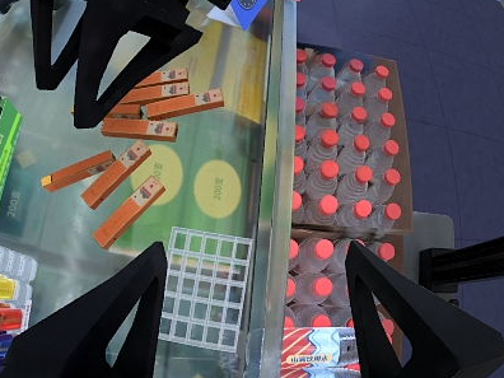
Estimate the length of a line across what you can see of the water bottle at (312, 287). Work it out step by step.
True size ≈ 5.9 cm
Endpoints: (312, 271), (312, 304)
Size in pixels = 304 - 271 = 33 px
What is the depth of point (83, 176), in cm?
28.2
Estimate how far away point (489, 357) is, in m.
0.050
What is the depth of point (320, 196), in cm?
58.8
